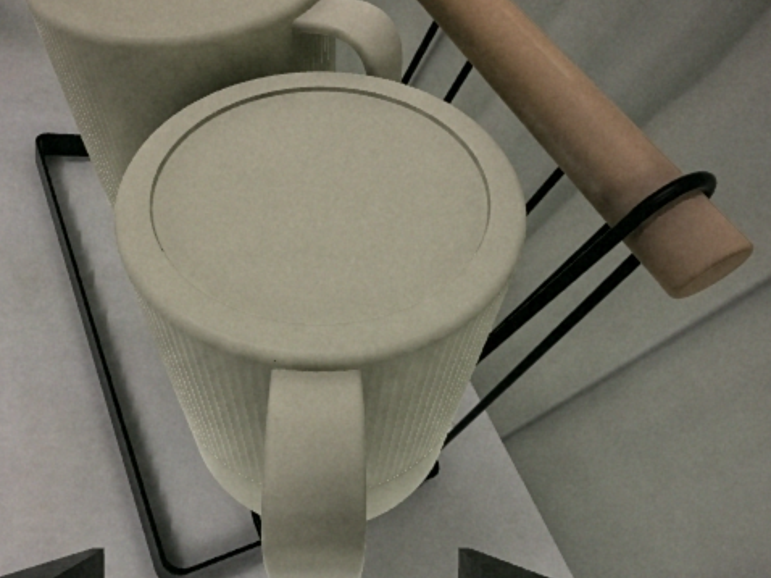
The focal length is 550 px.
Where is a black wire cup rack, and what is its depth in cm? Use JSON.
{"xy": [615, 176], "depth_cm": 10.1}
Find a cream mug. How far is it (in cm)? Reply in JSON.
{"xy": [270, 257], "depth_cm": 10.1}
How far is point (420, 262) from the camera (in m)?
0.10
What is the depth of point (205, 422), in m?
0.13
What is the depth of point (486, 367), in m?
0.31
